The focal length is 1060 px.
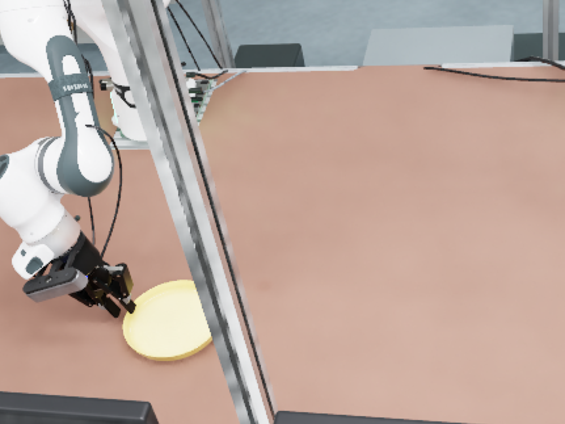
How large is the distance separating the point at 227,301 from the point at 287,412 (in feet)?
0.468

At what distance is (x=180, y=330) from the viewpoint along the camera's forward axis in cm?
190.1

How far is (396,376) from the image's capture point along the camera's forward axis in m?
1.748

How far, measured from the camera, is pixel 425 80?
7.642 feet

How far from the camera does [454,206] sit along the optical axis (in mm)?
2022

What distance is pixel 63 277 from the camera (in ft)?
5.759

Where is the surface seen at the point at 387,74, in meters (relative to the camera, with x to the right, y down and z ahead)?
(0.232, -0.304, 2.371)

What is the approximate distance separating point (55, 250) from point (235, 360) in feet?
2.062

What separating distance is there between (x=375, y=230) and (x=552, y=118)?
456mm

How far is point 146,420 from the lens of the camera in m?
1.136

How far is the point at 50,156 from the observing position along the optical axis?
5.704ft

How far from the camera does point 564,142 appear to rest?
82.81 inches

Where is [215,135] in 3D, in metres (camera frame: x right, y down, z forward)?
(-0.145, -0.164, 2.313)

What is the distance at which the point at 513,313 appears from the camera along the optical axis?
1805 millimetres

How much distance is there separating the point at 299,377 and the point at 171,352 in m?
0.242

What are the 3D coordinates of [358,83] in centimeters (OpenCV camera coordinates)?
(16.7, -28.3, 236.4)
